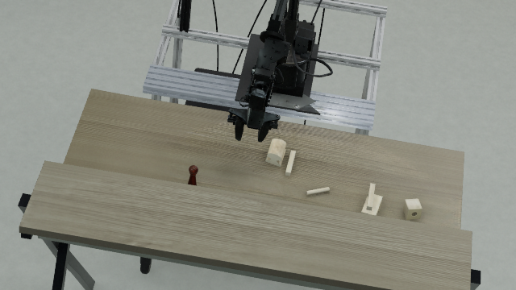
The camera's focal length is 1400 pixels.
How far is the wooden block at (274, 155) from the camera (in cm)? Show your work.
Real size ~ 5.5 cm
Edges: (272, 164), (280, 139)
Size in pixels = sqrt((280 - 272)**2 + (164 - 139)**2) = 26 px
Depth = focal length * real size / size in pixels = 1400 * 5.5 / 26 = 296.2 cm
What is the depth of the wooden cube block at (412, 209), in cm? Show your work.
Real size ~ 3.9 cm
Edges: (412, 199), (412, 218)
Size in pixels = 218 - 199 = 19 px
Depth = focal length * real size / size in pixels = 1400 * 3.9 / 19 = 287.4 cm
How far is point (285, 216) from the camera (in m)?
2.54
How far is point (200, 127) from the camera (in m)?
2.91
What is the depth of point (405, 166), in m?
2.88
